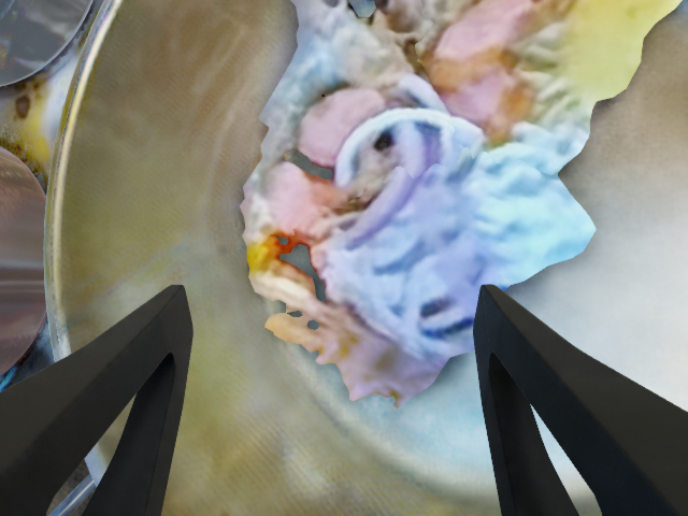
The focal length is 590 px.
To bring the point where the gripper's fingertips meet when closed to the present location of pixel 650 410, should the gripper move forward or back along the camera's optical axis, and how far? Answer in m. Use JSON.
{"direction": "back", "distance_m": 0.054}

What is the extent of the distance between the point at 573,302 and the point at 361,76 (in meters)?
0.133

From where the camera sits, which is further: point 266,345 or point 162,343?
point 266,345

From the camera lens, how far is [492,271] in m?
0.221

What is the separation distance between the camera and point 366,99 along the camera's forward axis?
0.261m

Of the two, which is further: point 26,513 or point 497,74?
point 497,74

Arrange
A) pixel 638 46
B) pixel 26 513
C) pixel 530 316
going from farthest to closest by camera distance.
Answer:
1. pixel 638 46
2. pixel 530 316
3. pixel 26 513

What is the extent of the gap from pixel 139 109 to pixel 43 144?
0.130 meters

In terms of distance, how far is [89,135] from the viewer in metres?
0.240

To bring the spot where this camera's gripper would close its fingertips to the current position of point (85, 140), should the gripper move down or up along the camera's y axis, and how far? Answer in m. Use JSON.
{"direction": "up", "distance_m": 0.058}

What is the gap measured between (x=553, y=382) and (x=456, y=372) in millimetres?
171

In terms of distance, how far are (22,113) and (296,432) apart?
25.5 centimetres

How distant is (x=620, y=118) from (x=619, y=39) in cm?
3.1

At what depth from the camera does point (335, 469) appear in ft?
0.830

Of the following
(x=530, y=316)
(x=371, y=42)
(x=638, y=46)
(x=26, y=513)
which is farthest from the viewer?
(x=371, y=42)

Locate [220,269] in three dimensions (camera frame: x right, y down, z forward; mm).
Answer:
(-57, 5, 274)

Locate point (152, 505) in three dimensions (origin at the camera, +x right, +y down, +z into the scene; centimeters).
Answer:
(-3.5, 4.5, 10.8)

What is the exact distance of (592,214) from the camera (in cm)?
23.9

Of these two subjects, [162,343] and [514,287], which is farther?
[514,287]

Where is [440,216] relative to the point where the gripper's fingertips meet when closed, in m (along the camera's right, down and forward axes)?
(0.041, -0.027, 0.108)

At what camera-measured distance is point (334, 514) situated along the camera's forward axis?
24.0cm

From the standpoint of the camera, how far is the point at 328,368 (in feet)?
0.891

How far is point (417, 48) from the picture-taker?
0.257m

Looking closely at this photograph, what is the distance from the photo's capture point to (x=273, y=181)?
27.7cm

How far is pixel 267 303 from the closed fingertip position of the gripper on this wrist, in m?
0.155

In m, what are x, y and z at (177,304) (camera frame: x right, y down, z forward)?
(-0.034, 0.009, 0.120)

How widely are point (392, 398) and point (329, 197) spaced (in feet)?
0.306
